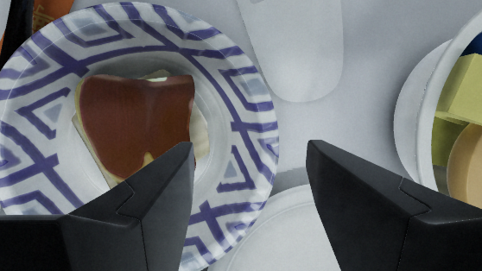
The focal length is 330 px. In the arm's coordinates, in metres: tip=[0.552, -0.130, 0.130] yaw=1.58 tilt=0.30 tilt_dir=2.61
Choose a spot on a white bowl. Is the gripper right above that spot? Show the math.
White bowl: pixel (412, 102)
Going straight down, the gripper lands at: (212, 118)
Offset right in the picture ≈ 0.112 m
Offset up in the picture ≈ 0.008 m
Picture right, in the arm's axes = (cos(yaw), sin(yaw)) = (cos(1.58), sin(1.58)) = (-0.009, 1.000)
Picture up, in the arm's axes = (-sin(yaw), cos(yaw)) = (-1.000, -0.009)
Move = offset right · picture right + offset up · picture up = 0.112 · (-0.009, 1.000) + 0.008 · (-1.000, -0.009) = (-0.009, 0.112) m
New position = tip + move = (0.552, -0.130) + (-0.009, 0.112) = (0.543, -0.018) m
Length of the move = √((-0.009)² + 0.112²) = 0.112 m
Lined up (within 0.02 m)? 0.112 ≥ 0.02, so no
